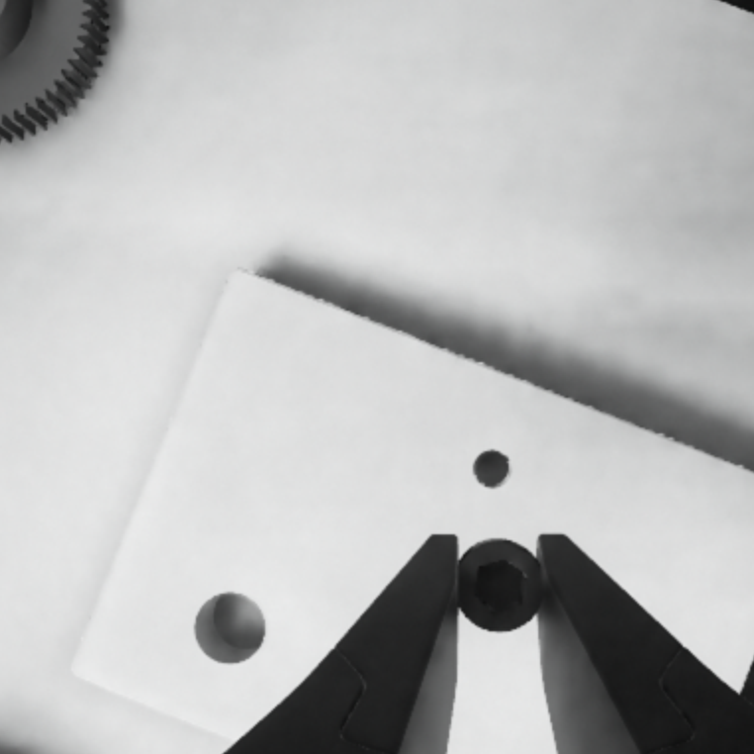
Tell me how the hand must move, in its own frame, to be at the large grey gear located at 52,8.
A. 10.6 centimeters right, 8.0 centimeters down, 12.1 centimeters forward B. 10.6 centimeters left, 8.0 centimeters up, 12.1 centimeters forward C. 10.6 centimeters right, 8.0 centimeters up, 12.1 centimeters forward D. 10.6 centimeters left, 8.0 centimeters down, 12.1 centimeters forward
B
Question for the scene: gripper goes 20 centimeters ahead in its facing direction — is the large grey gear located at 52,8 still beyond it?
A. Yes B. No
B
